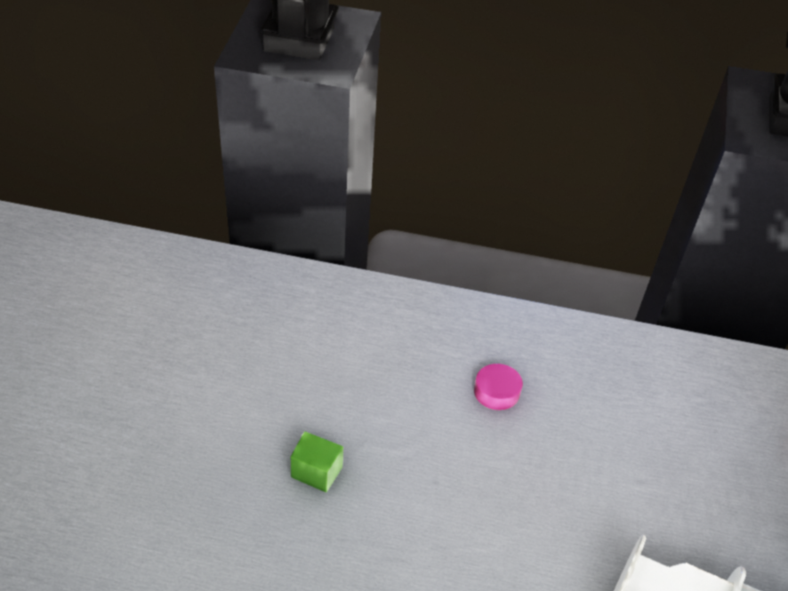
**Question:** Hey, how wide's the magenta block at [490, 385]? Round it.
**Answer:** About 3 cm.

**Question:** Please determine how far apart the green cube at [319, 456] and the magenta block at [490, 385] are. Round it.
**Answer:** About 15 cm.

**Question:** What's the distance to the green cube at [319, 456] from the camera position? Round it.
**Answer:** About 71 cm.

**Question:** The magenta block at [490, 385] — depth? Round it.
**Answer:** About 76 cm.

